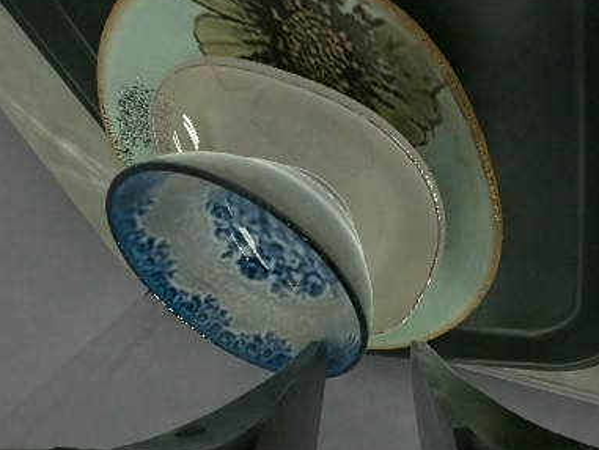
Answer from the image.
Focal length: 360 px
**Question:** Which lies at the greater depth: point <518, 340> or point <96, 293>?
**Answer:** It's point <96, 293>.

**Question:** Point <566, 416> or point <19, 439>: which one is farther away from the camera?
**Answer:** Point <19, 439>.

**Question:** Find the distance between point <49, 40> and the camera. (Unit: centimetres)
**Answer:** 22.0 cm from the camera.

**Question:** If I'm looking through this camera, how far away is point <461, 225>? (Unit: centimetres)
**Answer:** That's 14.5 cm.

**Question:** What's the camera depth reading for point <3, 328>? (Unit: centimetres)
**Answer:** It's 33.0 cm away.

